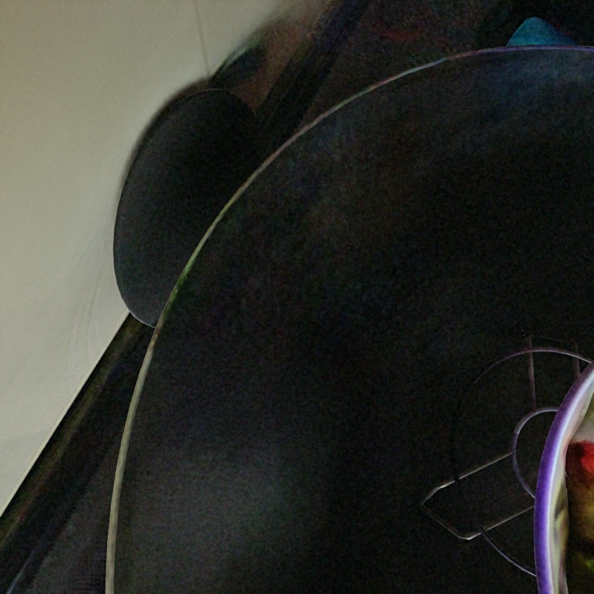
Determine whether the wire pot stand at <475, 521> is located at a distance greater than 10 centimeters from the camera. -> yep
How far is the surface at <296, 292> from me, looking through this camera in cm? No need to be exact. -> approximately 20 centimeters
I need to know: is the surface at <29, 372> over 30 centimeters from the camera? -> nope
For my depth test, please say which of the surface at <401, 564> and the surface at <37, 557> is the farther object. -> the surface at <37, 557>
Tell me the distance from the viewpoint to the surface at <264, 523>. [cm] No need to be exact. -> approximately 18 centimeters
